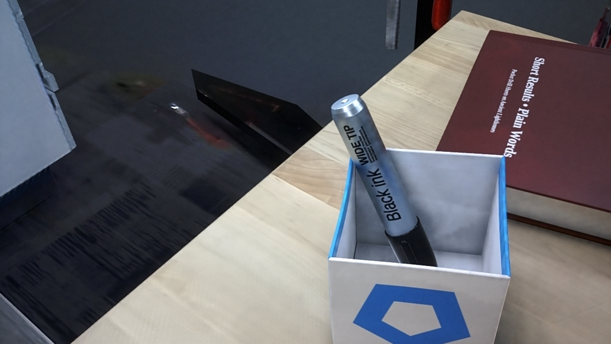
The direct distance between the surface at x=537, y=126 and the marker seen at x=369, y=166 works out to 0.178 m.
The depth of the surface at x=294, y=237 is 0.443 m.
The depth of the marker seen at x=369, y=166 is 0.351 m.
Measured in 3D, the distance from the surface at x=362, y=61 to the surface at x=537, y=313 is 1.861 m.
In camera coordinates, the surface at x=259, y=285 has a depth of 0.413 m.
